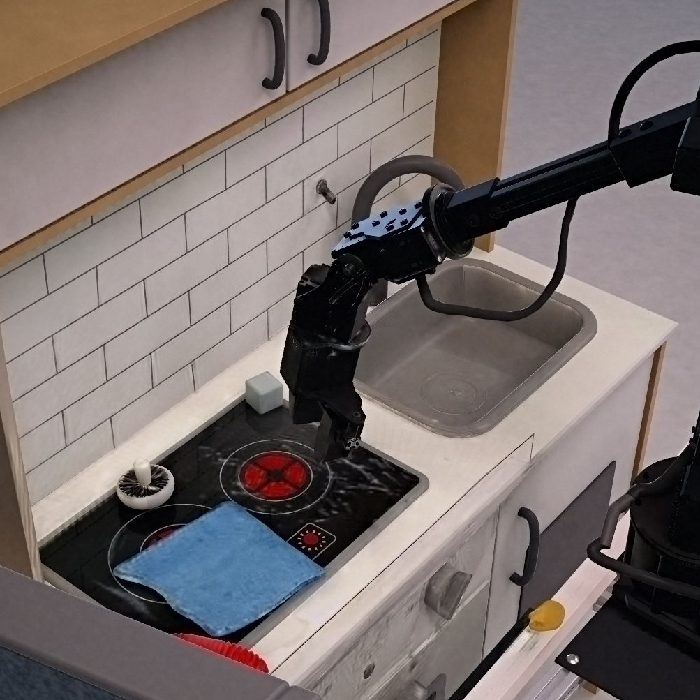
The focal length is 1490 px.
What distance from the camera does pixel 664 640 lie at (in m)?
1.053

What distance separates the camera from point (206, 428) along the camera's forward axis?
1272mm

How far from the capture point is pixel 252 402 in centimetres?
128.9

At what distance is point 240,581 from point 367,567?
10.1cm

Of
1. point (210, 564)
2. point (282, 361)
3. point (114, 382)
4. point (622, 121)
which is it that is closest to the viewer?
point (282, 361)

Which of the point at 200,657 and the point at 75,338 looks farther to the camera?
the point at 75,338

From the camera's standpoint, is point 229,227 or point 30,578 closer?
point 30,578

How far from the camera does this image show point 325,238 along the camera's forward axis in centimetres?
138.9

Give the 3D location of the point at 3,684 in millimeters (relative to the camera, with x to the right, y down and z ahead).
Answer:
(-189, 182, 810)

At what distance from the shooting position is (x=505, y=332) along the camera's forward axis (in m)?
1.499

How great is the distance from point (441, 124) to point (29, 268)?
0.523 m

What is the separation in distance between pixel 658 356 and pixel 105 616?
776 millimetres

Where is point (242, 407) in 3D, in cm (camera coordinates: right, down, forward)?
(-9.4, 5.0, 129.5)

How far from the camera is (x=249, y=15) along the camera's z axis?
3.502ft

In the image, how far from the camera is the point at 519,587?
1.385 metres

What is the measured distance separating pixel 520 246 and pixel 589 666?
150.0cm

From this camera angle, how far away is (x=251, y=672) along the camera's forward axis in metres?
0.764
